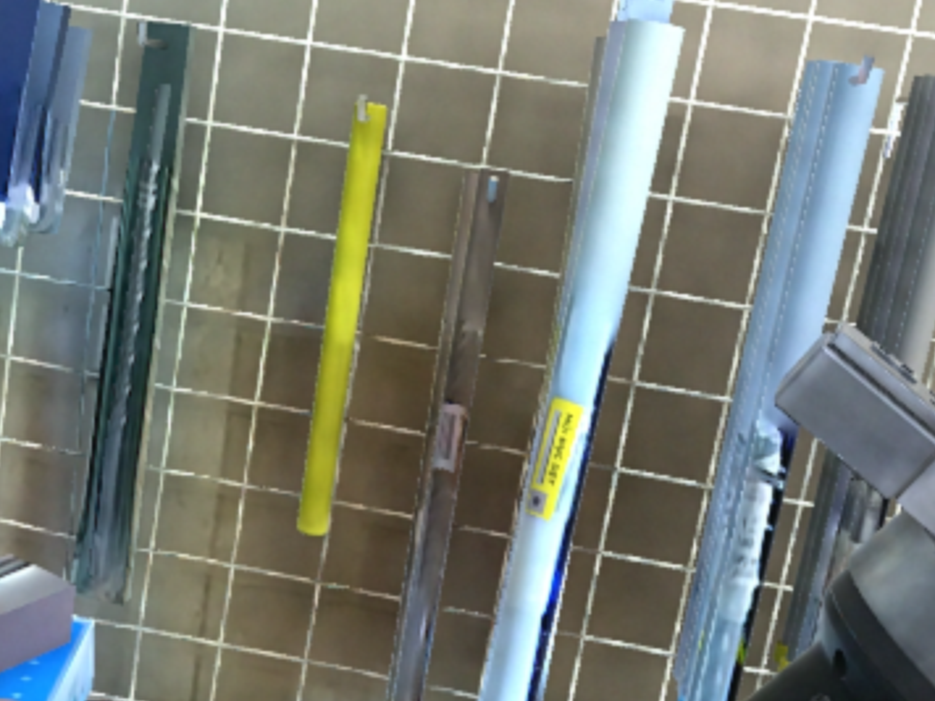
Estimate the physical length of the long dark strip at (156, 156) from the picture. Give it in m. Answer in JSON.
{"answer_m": 0.331}
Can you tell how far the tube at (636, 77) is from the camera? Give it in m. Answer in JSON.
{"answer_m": 0.604}
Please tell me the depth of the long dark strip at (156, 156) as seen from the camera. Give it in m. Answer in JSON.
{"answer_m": 0.825}
